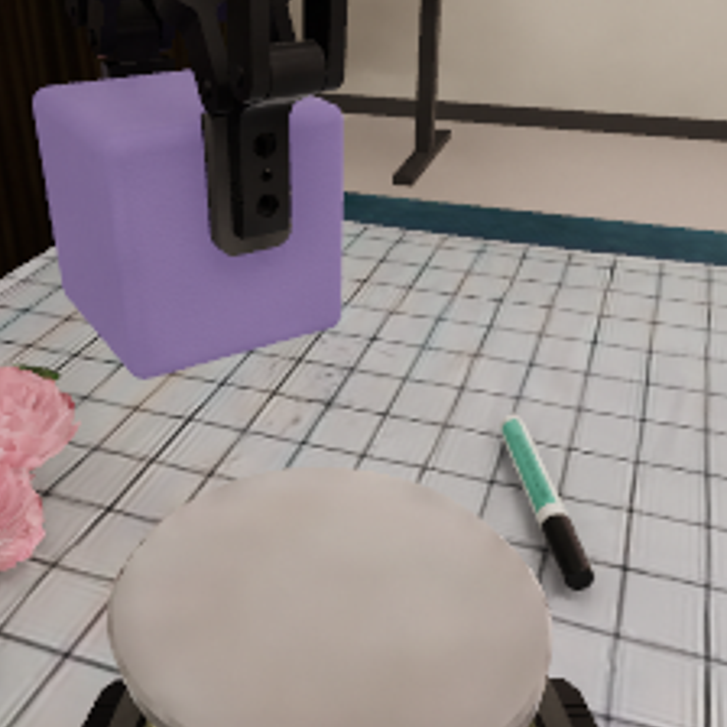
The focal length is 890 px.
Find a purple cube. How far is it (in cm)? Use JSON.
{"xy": [111, 150], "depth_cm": 21.8}
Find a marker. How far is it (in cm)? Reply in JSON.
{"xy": [543, 488], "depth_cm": 47.0}
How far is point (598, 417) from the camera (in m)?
0.558
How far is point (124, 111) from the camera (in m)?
0.239
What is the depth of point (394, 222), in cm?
86.4
